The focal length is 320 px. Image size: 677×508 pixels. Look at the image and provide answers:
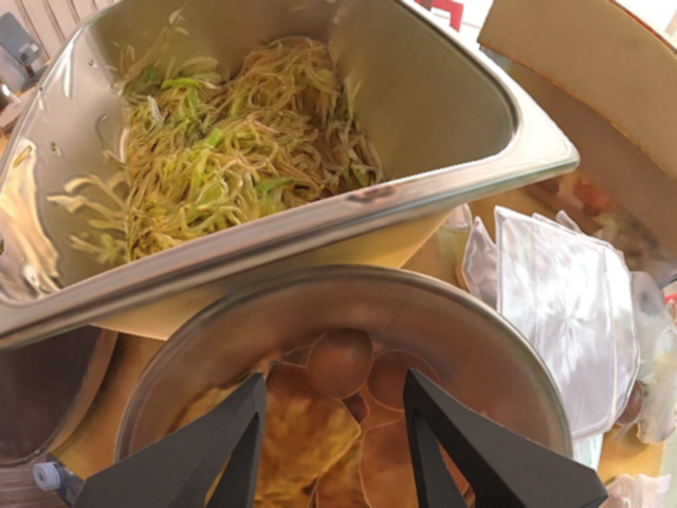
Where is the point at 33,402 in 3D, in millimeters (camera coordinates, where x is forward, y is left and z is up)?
(163, 268, -130)

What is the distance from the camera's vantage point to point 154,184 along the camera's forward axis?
9.10 inches

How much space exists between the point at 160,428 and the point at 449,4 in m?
1.987

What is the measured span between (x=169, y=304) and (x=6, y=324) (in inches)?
2.59

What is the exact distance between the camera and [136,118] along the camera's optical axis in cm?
25.7

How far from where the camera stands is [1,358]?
172 mm

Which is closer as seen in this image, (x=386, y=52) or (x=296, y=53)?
(x=386, y=52)

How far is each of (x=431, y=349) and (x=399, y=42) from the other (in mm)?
196

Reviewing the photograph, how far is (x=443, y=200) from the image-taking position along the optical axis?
86 mm

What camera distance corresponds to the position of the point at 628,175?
19.0 cm

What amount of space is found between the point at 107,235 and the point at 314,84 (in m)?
0.223

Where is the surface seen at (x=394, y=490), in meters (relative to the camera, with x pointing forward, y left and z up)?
(0.133, -0.029, -0.125)

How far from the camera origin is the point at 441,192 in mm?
87

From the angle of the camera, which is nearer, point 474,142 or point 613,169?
point 474,142

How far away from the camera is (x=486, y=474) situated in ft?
0.151

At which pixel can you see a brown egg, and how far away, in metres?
(345, 366), 0.164 metres

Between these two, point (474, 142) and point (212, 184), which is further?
point (212, 184)

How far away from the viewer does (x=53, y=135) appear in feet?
0.430
